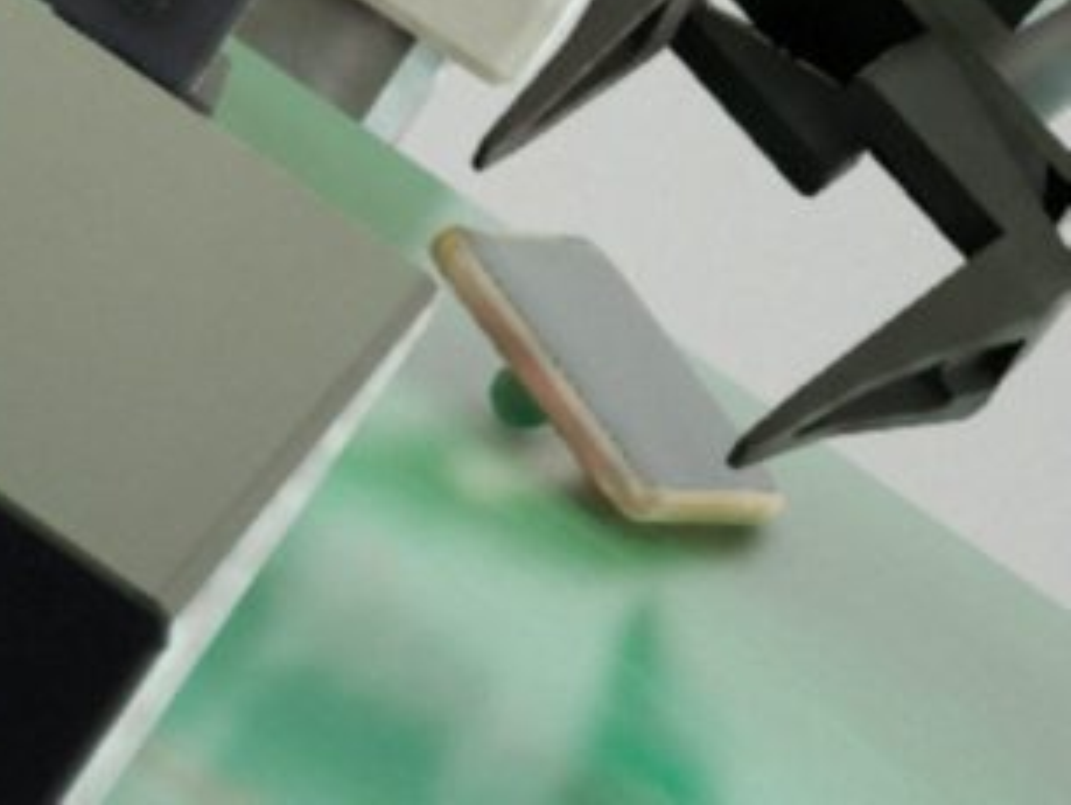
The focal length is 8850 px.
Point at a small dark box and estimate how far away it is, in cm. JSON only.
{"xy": [148, 15], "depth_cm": 196.1}
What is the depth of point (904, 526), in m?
2.300
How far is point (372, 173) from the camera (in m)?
2.307
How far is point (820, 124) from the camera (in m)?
2.118
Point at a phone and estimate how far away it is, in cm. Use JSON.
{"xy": [670, 418], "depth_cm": 208.5}
